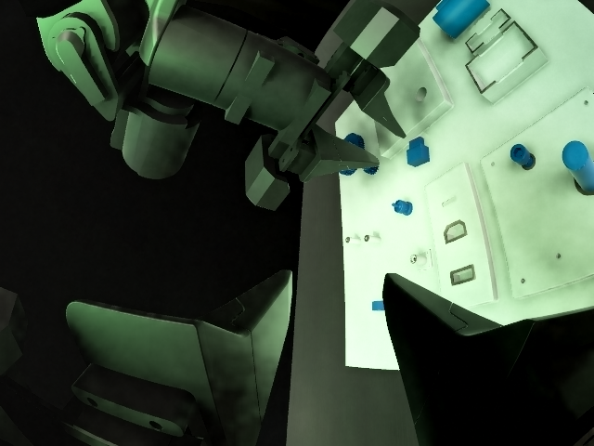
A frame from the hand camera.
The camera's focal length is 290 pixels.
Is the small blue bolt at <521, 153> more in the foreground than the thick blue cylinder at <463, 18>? yes
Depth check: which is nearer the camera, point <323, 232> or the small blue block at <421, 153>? Pretty sure it's the small blue block at <421, 153>.
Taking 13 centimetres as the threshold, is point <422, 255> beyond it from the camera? yes
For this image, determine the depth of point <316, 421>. Depth: 36 centimetres.
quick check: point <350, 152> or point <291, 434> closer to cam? Point <350, 152> is closest.
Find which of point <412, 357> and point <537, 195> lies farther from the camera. It would be point <537, 195>.
